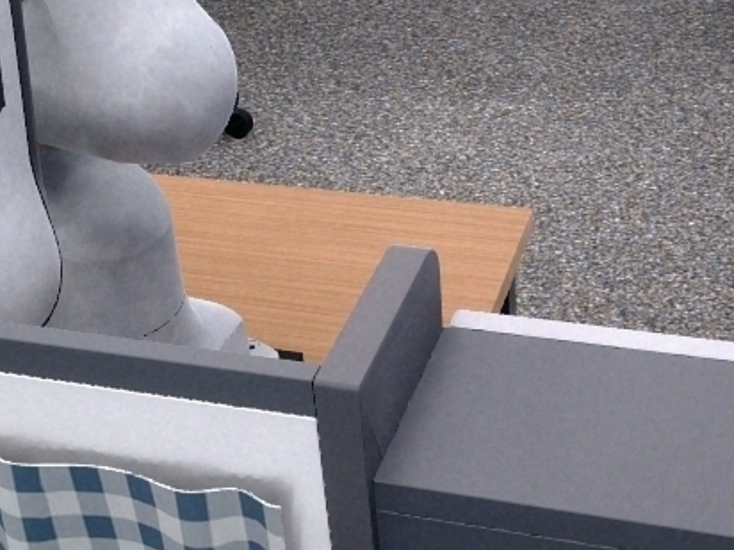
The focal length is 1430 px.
How far from the camera would you say point (405, 469) is? I need it in m.
0.36 m
Check which of point (587, 166) and point (683, 324) is farther from the camera.
Point (587, 166)
Checking: how far is point (693, 267) from my camera right now? I need it in m.
2.27 m
does point (287, 529) sit further than 0.18 m away from the lens
Yes
Give me the depth of point (353, 315). I need it in m.
0.37 m
